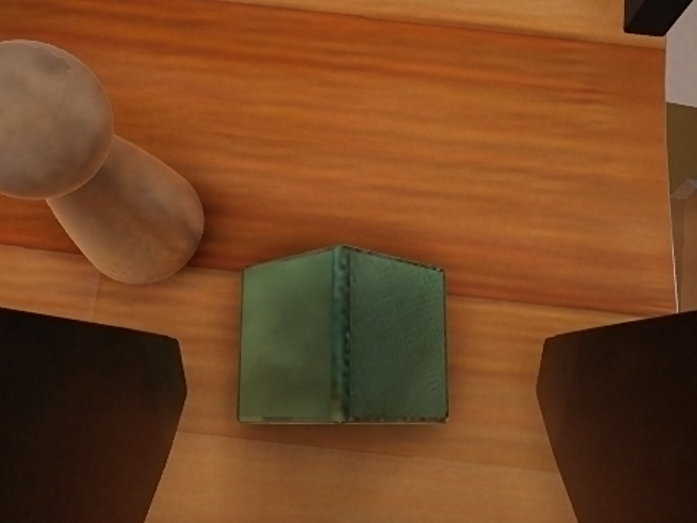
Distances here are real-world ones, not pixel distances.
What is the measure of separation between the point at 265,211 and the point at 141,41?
0.05 metres

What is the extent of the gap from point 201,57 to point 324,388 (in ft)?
0.25

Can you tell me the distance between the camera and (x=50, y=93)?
0.09 m

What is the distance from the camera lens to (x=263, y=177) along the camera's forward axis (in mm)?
145

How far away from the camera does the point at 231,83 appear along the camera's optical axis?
0.491 feet

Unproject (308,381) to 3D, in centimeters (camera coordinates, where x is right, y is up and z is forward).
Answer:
(-0.7, -2.0, 12.1)

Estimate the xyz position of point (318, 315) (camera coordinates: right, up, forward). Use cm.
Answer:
(-0.5, -0.9, 12.2)

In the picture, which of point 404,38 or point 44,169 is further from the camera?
point 404,38

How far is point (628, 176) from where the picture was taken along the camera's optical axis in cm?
14.5

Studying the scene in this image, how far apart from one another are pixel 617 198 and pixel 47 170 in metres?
0.11

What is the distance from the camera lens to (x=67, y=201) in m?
0.11

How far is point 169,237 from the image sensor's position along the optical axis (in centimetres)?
12.9

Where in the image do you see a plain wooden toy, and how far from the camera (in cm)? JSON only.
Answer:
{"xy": [58, 119], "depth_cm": 8.7}

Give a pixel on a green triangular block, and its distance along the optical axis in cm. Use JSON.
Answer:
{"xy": [312, 361], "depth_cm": 12.1}

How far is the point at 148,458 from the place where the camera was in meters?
0.10

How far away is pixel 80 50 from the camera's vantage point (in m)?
0.15

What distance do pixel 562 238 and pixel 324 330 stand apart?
54 mm

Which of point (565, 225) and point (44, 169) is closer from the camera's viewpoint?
point (44, 169)

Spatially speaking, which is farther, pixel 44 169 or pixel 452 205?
pixel 452 205
